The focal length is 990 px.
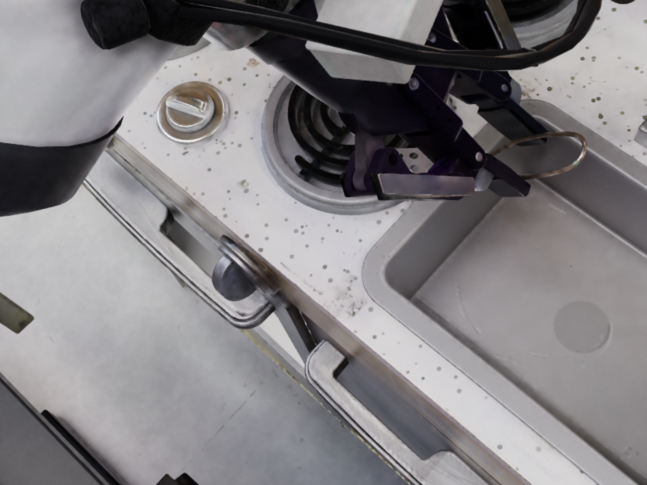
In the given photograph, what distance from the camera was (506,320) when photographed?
701mm

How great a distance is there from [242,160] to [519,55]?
387 mm

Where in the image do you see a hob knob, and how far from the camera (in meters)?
(189, 118), 0.711 meters

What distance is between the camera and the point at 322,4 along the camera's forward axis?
37.5 centimetres

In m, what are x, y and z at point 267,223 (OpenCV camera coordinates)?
(-0.039, -0.013, 0.682)

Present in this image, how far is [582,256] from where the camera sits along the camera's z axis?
0.71m

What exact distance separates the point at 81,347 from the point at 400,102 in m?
0.91

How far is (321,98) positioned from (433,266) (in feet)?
0.92

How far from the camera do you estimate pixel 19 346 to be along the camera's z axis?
1.29m

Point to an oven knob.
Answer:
[239,288]

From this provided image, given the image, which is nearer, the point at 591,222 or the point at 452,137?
the point at 452,137

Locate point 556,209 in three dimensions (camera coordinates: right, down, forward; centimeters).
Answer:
(17.1, -2.4, 72.8)

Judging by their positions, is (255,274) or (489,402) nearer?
(489,402)

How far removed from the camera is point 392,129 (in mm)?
468

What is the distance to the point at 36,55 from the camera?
28.9 centimetres

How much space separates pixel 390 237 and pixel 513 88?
0.566 feet

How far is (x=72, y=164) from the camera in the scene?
0.32m

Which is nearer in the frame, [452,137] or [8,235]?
[452,137]

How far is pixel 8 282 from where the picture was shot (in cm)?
133.3
